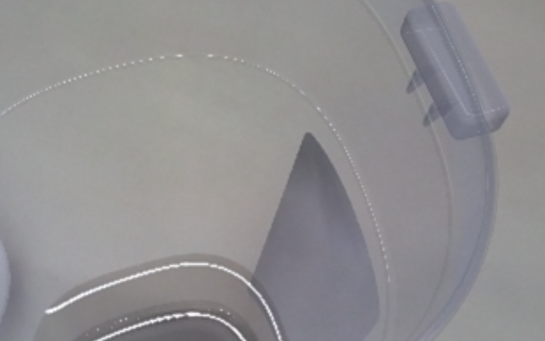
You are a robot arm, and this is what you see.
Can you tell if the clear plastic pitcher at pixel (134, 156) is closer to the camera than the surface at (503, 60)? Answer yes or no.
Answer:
Yes
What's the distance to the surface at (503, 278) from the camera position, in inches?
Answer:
11.0 in
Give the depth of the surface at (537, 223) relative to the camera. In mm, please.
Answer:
289 mm
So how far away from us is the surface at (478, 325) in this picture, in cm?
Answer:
27.0 cm
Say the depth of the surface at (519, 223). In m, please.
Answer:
0.288 m
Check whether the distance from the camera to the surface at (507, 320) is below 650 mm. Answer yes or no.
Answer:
Yes
